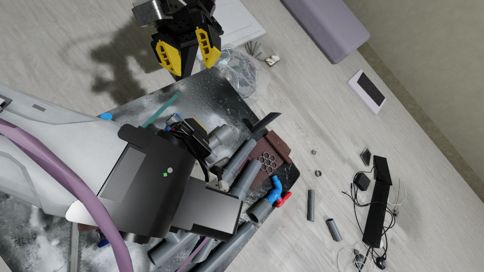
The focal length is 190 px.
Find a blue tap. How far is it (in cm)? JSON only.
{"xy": [267, 202], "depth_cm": 49.5}
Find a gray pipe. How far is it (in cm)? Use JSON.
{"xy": [218, 254], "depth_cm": 41.2}
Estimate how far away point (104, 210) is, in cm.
10.9
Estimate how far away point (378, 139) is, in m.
1.360
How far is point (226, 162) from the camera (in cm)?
51.7
